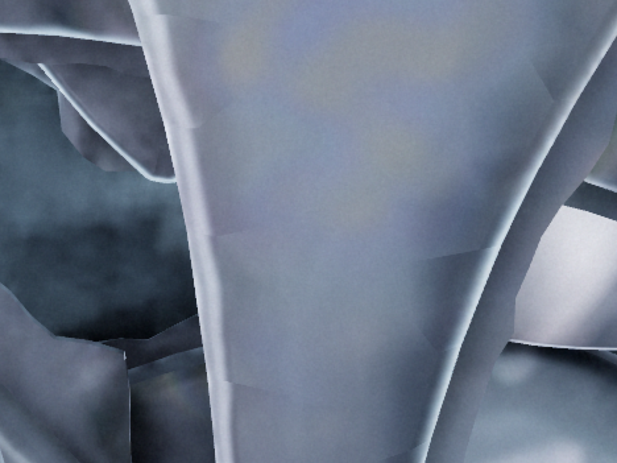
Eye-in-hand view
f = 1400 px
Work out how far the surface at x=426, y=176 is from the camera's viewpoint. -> 11.0 cm.
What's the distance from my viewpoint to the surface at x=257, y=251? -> 11.0 cm.
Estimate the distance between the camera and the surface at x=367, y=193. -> 11.0 cm.
